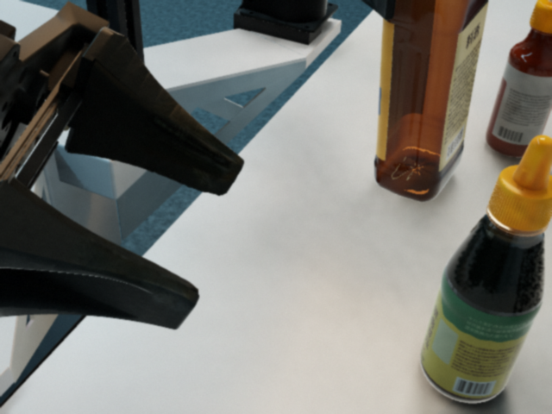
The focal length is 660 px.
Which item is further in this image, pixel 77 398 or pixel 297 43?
pixel 297 43

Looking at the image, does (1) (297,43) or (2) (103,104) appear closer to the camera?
(2) (103,104)

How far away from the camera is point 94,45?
23.6cm

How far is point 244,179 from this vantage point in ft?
1.90

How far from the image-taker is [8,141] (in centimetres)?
25.1

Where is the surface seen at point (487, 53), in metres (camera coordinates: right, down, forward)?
(0.254, -0.185, 0.795)

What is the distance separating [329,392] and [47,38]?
27.4 centimetres

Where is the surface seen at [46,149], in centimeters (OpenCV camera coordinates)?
(-7.9, -2.0, 22.6)

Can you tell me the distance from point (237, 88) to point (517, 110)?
0.28 m

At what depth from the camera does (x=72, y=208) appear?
644mm

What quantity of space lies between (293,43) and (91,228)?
30.5 cm

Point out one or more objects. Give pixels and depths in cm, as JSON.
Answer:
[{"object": "large brown seasoning bottle", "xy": [432, 122], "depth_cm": 49.9}, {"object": "dark seasoning bottle", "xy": [497, 263], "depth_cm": 34.5}]

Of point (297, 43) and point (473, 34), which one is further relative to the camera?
point (297, 43)

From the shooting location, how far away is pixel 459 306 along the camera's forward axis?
366 mm

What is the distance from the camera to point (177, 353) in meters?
0.43

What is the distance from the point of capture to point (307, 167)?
0.60 meters

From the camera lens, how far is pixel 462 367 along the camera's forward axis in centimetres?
38.8

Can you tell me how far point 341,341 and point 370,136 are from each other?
10.09 inches
